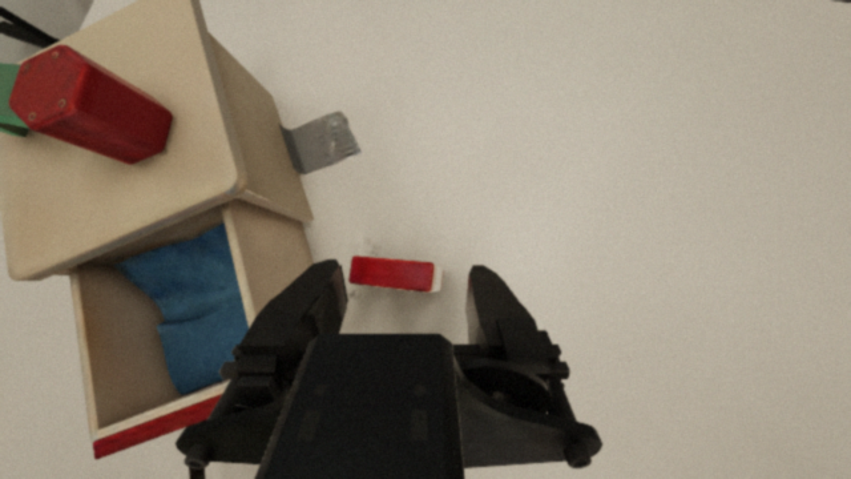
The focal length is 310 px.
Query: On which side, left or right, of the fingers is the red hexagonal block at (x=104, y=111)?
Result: Left, as far as I can tell.
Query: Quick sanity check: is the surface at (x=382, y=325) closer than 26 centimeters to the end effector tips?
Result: Yes.
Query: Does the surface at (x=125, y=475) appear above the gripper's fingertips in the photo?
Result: No.
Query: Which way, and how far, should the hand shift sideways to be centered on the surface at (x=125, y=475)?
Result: From here, 24.5 centimeters left.
